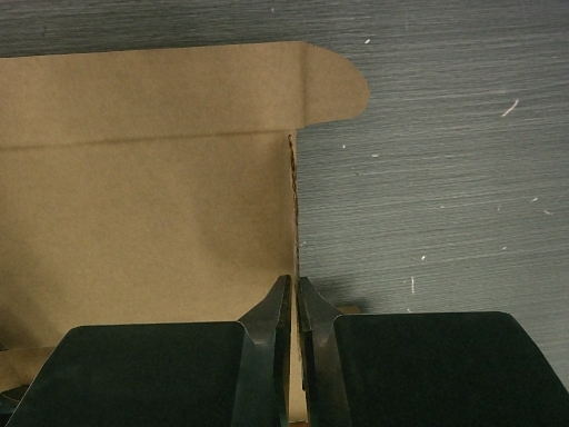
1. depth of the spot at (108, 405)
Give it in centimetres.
Roughly 2.7cm from the viewpoint.
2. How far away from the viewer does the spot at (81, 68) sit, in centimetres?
Roughly 9.6cm.
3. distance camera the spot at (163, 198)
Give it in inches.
The depth is 4.9in.
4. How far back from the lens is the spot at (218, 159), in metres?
Its depth is about 0.117m.
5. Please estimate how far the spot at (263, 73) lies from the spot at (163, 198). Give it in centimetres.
Roughly 6.9cm.
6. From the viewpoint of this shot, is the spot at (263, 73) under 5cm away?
No.
